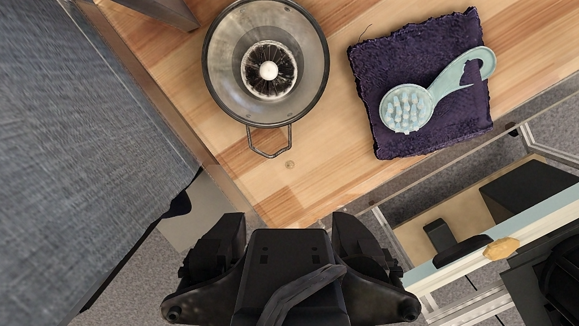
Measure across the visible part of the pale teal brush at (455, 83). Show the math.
Actual span ≈ 10.2 cm
Edge pixels: (382, 120), (496, 63)
Span in pixels = sqrt((496 - 382)^2 + (120 - 63)^2) = 127 px
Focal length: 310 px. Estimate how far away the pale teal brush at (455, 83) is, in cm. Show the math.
Depth = focal length * actual span / span in pixels = 310 * 10.2 / 127 = 24.9 cm
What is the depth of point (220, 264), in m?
0.136
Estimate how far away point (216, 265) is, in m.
0.135
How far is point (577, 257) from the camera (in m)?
0.290
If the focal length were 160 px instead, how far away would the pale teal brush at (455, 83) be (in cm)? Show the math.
Depth = focal length * actual span / span in pixels = 160 * 10.2 / 127 = 12.9 cm
